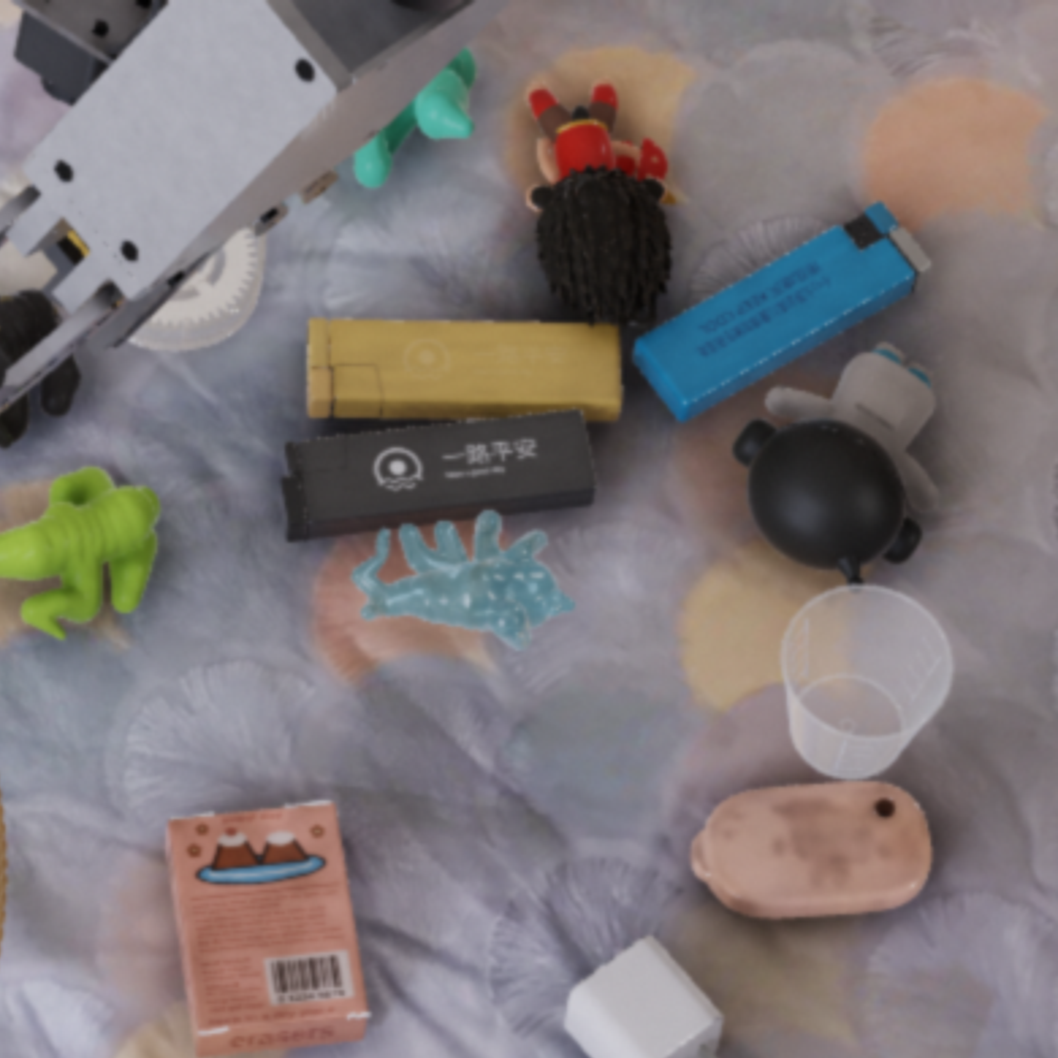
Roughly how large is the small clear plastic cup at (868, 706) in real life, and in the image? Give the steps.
Actual span: about 4.9 cm
Edge pixels: (868, 585), (868, 778)
Span in pixels = 778 - 585 = 193 px
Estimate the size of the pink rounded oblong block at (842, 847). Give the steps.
Actual span: about 6.0 cm
Edge pixels: (689, 858), (930, 842)
Span in pixels = sqrt((930 - 689)^2 + (858 - 842)^2) = 242 px
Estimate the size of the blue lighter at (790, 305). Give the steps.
Actual span: about 8.0 cm
Edge pixels: (652, 385), (911, 237)
Span in pixels = sqrt((911 - 652)^2 + (385 - 237)^2) = 298 px
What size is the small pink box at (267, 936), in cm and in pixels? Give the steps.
Actual span: about 6.0 cm
Edge pixels: (249, 811), (284, 1049)
Span in pixels = sqrt((284 - 249)^2 + (1049 - 811)^2) = 241 px
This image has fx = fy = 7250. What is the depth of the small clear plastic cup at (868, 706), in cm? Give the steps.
Depth = focal length * actual span / span in pixels = 7250 * 4.9 / 193 = 184.1 cm
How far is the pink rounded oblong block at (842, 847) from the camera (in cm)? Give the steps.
Depth = focal length * actual span / span in pixels = 7250 * 6.0 / 242 = 179.8 cm
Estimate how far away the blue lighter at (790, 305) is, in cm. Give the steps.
Depth = focal length * actual span / span in pixels = 7250 * 8.0 / 298 = 194.6 cm
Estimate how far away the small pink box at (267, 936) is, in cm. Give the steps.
Depth = focal length * actual span / span in pixels = 7250 * 6.0 / 241 = 180.5 cm
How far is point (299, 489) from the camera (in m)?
1.837
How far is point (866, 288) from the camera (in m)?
1.870
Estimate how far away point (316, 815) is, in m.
1.790
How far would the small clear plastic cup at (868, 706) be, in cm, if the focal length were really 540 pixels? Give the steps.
Depth = focal length * actual span / span in pixels = 540 * 4.9 / 193 = 13.7 cm
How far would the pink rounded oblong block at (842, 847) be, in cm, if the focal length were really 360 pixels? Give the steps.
Depth = focal length * actual span / span in pixels = 360 * 6.0 / 242 = 8.9 cm
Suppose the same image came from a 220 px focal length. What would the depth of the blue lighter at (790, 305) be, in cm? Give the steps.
Depth = focal length * actual span / span in pixels = 220 * 8.0 / 298 = 5.9 cm
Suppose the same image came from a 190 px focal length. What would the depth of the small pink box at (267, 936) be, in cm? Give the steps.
Depth = focal length * actual span / span in pixels = 190 * 6.0 / 241 = 4.7 cm
